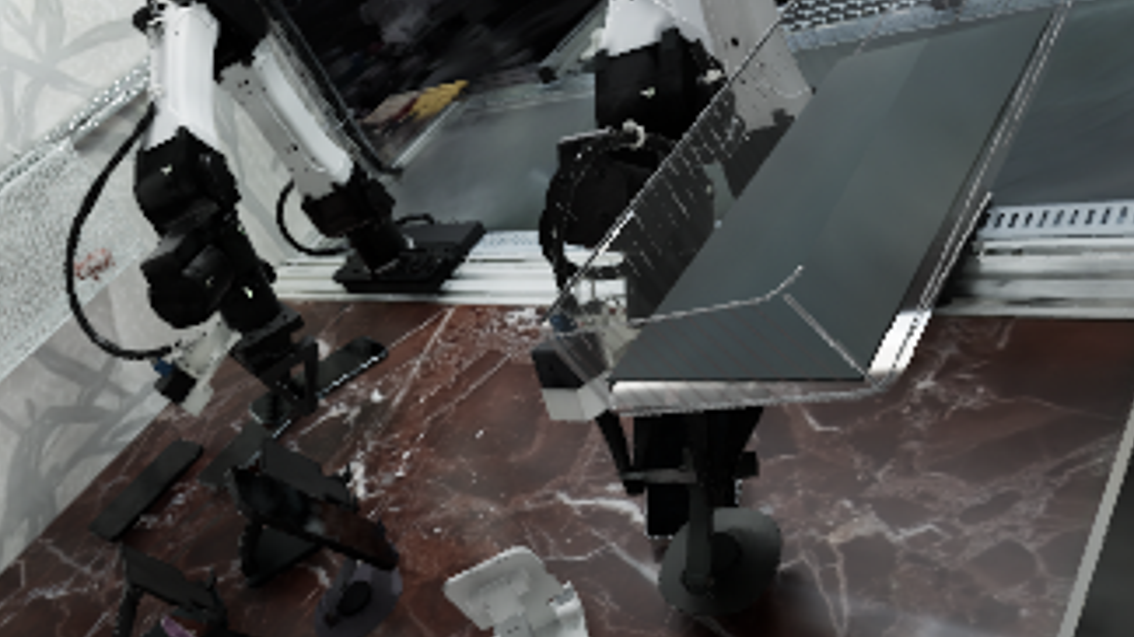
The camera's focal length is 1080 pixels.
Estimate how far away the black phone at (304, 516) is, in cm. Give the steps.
Real span: about 15.2 cm
Endpoints: (227, 485), (395, 554)
Span in the image = sqrt((395 - 227)^2 + (554 - 485)^2) = 182 px
Depth = focal length * real span / span in the image = 1080 * 15.2 / 182 = 90.2 cm
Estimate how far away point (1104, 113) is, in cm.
93.8
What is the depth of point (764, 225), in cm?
44.3
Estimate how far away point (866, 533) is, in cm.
69.9
